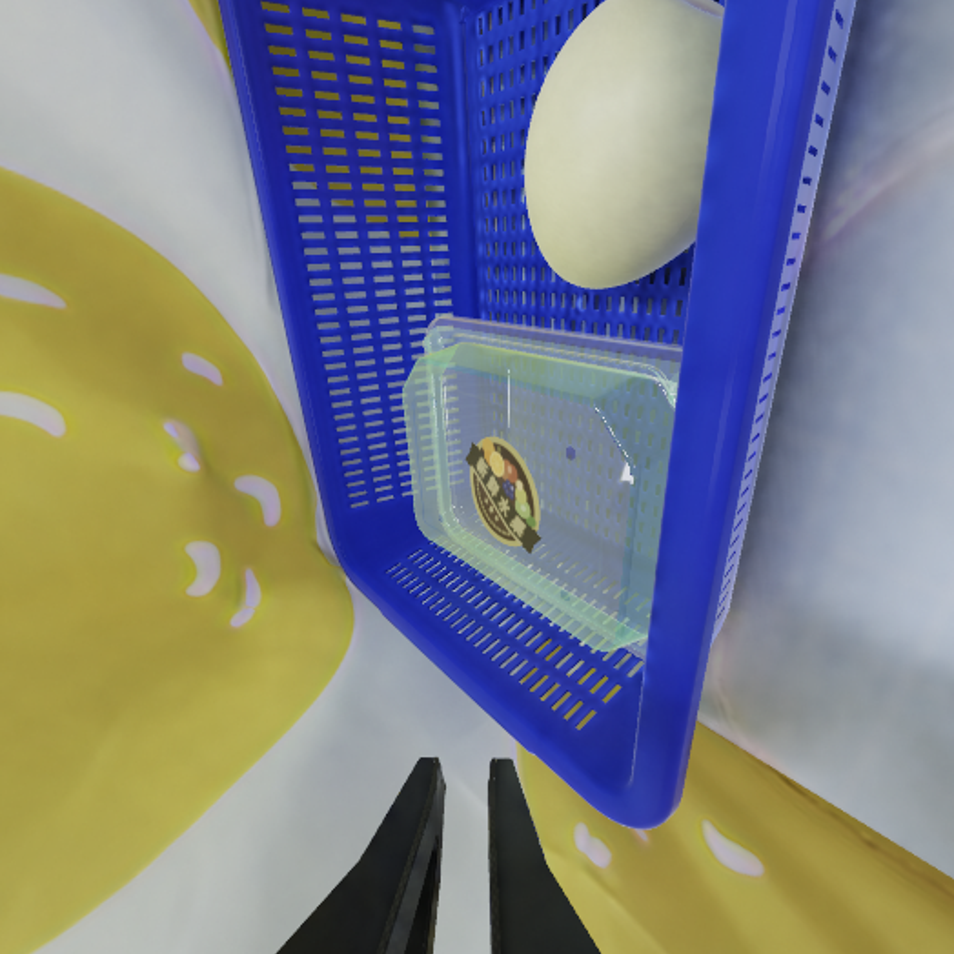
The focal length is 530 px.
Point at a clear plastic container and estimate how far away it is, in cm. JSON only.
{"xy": [603, 505], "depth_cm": 19.0}
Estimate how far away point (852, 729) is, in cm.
22.8
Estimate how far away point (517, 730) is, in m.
0.234
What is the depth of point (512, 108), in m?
0.262
